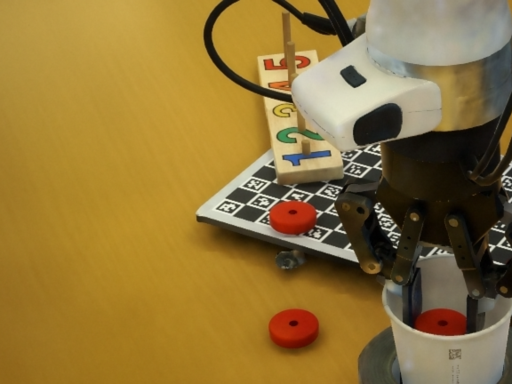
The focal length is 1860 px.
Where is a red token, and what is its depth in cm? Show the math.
Pixel: (300, 329)
Opposite edges: (268, 328), (319, 328)
Size in pixels = 319 − 268 = 51 px
Physical size ≈ 3.7 cm
Depth = focal length × physical size ÷ size in pixels = 1860 × 3.7 ÷ 51 = 134.9 cm
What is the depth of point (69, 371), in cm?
135.0
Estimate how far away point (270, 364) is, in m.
1.346
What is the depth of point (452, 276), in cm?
126.8
